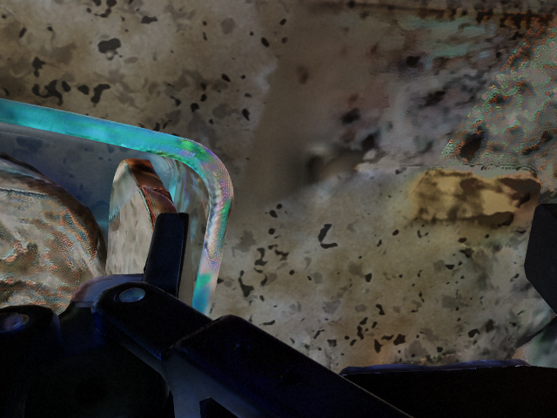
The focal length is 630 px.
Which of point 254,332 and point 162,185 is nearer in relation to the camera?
point 254,332

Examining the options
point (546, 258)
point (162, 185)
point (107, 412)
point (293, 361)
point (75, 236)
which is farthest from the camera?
point (75, 236)

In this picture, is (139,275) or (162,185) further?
(162,185)

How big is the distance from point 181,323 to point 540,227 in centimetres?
9.8

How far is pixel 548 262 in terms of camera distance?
152 millimetres

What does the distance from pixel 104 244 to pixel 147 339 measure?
0.709 ft

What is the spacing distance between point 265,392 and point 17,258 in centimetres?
24.4

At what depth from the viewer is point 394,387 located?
0.307ft

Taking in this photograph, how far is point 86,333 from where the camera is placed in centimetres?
10.9

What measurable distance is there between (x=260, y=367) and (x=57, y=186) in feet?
0.75

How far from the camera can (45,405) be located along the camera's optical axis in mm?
105

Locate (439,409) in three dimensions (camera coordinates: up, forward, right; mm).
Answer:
(-28, 89, 22)

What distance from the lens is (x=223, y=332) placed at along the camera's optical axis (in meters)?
0.09

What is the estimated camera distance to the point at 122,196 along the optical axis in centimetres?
28.0

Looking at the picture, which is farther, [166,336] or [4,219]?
[4,219]

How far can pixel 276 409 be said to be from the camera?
7.9 cm

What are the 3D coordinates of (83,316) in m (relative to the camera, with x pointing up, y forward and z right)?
(-0.019, 0.114, -0.035)

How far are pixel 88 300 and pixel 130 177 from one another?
0.15m

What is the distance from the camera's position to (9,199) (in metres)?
0.28

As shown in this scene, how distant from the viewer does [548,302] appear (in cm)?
15.2

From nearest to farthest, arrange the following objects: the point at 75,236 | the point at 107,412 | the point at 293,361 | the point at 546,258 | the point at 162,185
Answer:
1. the point at 293,361
2. the point at 107,412
3. the point at 546,258
4. the point at 162,185
5. the point at 75,236

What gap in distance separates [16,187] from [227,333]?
21.8cm

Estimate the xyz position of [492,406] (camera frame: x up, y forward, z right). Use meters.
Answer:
(-0.028, 0.089, 0.030)
